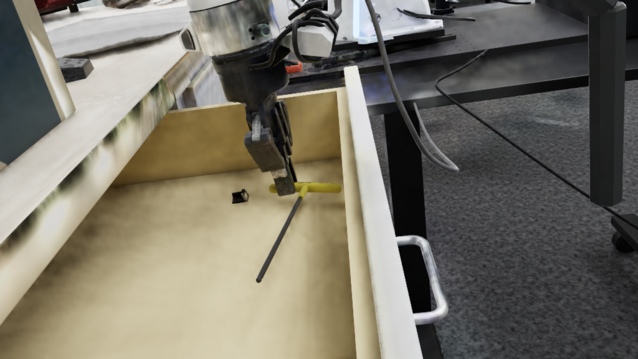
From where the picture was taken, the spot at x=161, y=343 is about forty-seven centimetres away.
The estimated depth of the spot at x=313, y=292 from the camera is fifty centimetres.
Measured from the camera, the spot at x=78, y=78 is sixty-eight centimetres away.
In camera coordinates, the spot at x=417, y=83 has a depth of eighty-five centimetres.
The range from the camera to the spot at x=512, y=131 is two hundred forty centimetres.
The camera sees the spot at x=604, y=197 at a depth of fifty-five centimetres.
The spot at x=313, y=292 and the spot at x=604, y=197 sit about thirty-one centimetres from each other.
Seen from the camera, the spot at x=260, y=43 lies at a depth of fifty-four centimetres.
